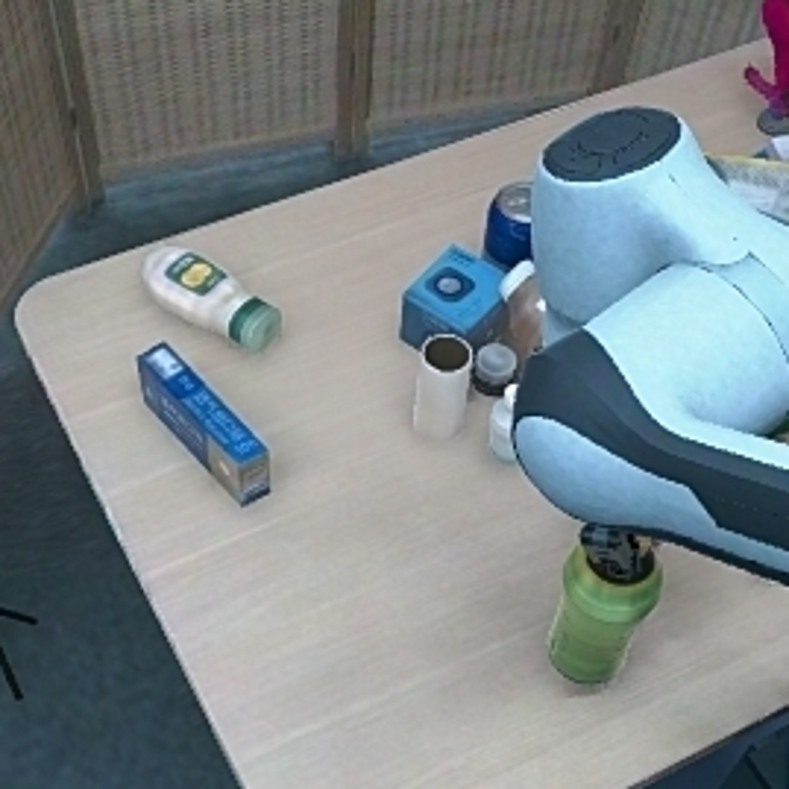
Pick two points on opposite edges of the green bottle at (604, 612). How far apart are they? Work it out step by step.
Actual span ~ 6.0 cm
Opposite edges: (560, 602), (641, 621)
Span in the image = sqrt((641 - 560)**2 + (621 - 602)**2) = 83 px
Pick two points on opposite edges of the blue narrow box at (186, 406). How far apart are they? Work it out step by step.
Actual span ~ 17.0 cm
Opposite edges: (138, 355), (269, 494)
Span in the image = sqrt((269 - 138)**2 + (494 - 355)**2) = 191 px
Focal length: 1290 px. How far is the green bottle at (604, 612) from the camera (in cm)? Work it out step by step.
Depth = focal length * actual span / span in the image = 1290 * 6.0 / 83 = 93.3 cm
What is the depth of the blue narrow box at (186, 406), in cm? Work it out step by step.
Depth = focal length * actual span / span in the image = 1290 * 17.0 / 191 = 114.8 cm
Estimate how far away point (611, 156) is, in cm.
62.3
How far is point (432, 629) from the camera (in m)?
1.074
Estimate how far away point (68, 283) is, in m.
1.277
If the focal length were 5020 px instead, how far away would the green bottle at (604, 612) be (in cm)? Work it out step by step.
Depth = focal length * actual span / span in the image = 5020 * 6.0 / 83 = 362.9 cm
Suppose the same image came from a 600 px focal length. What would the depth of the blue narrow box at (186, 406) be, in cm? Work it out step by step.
Depth = focal length * actual span / span in the image = 600 * 17.0 / 191 = 53.4 cm
